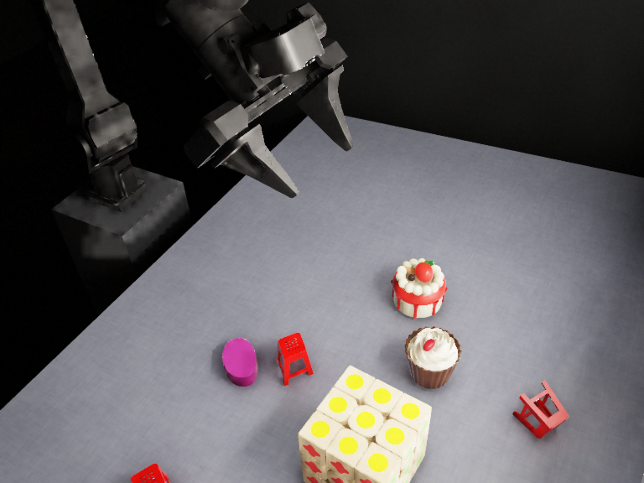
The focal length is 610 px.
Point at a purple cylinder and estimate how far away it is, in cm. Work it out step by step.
Pixel: (244, 362)
Edge pixels: (235, 338), (244, 386)
Apparent size = sqrt((244 - 235)**2 + (386 - 338)**2) = 49 px
True size ~ 5.7 cm
Depth = focal length * true size / apparent size = 610 * 5.7 / 49 = 71.0 cm
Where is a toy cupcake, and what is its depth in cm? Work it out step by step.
Pixel: (438, 360)
Edge pixels: (415, 382), (443, 330)
Apparent size = sqrt((443 - 415)**2 + (382 - 330)**2) = 59 px
True size ~ 6.5 cm
Depth = focal length * true size / apparent size = 610 * 6.5 / 59 = 67.2 cm
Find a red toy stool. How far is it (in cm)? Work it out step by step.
Pixel: (547, 419)
Edge pixels: (521, 422), (557, 398)
Apparent size = sqrt((557 - 521)**2 + (422 - 398)**2) = 43 px
True size ~ 4.4 cm
Depth = focal length * true size / apparent size = 610 * 4.4 / 43 = 62.4 cm
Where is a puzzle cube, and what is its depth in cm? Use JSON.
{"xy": [369, 446], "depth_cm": 51.8}
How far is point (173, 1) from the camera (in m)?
0.533
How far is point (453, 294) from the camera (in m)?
0.758
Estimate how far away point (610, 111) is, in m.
0.903
